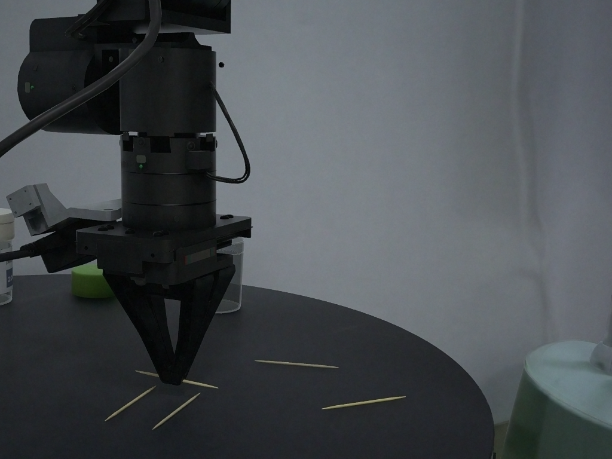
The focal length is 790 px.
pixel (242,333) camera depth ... 0.64 metres.
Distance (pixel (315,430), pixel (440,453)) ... 0.07 metres.
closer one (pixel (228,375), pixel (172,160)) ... Pixel (172,160).
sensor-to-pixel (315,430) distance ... 0.46 metres.
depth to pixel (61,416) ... 0.46 metres.
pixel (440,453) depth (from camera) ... 0.44 metres.
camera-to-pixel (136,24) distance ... 0.45 metres.
